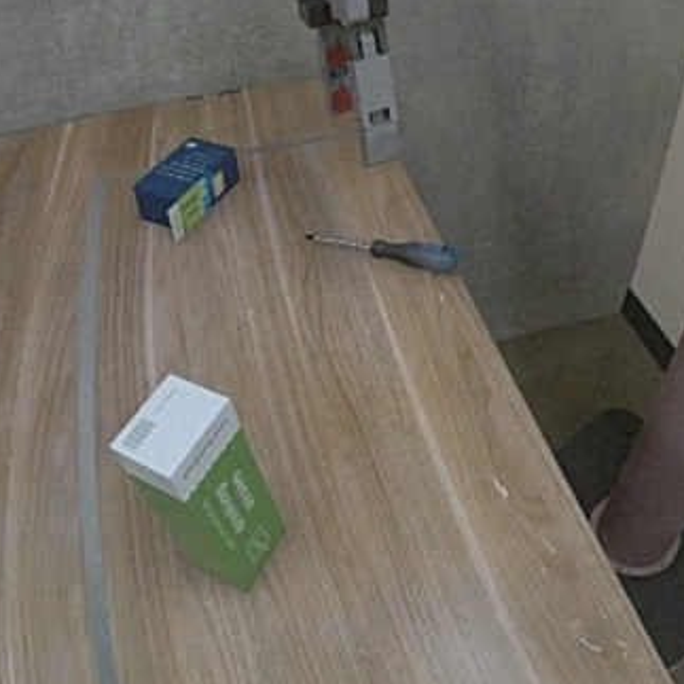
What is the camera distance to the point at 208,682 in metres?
0.537

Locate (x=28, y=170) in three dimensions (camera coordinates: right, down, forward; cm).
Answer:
(-55.4, -27.6, 108.0)

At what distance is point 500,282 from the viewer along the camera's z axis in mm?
1752

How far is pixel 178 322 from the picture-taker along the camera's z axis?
823 mm

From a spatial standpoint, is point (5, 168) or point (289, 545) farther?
point (5, 168)

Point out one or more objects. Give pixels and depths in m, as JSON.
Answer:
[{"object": "dark blue box", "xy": [191, 189], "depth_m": 0.913}, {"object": "screwdriver", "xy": [430, 261], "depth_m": 0.836}]

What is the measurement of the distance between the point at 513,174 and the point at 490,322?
489 mm

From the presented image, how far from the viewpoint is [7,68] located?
108.9 centimetres

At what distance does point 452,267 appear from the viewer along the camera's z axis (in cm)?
83.4

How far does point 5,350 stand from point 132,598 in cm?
38.2

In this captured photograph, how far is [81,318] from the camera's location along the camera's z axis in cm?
83.6

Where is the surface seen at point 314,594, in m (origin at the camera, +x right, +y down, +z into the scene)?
(-0.031, 0.226, 0.589)

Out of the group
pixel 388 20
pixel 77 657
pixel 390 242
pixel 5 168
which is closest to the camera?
pixel 77 657

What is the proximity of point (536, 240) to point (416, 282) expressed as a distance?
93.3 cm

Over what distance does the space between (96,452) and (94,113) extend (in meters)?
0.760

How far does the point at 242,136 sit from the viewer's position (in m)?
1.105

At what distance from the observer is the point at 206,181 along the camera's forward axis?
0.938m

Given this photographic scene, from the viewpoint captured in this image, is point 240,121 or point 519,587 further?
point 240,121
